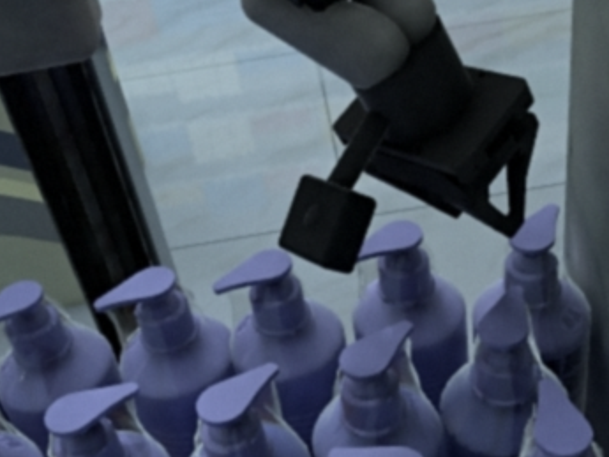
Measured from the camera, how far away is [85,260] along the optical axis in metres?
1.09

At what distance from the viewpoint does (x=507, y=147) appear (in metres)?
0.49

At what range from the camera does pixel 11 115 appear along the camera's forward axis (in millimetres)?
972

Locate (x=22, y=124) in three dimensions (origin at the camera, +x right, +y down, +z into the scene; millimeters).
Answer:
(-289, -107, 979)

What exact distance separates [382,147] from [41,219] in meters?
1.38

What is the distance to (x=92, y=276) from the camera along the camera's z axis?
3.644ft

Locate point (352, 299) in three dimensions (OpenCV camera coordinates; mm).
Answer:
(94, 138, 1795)

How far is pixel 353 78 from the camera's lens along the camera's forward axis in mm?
458

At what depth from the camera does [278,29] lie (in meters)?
0.45

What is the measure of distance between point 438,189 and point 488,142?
0.04 meters

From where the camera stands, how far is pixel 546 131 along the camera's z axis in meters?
2.15

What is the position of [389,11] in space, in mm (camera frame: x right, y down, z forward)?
(42, -106, 454)

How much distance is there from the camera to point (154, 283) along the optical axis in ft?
1.97

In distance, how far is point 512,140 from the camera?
0.49 meters
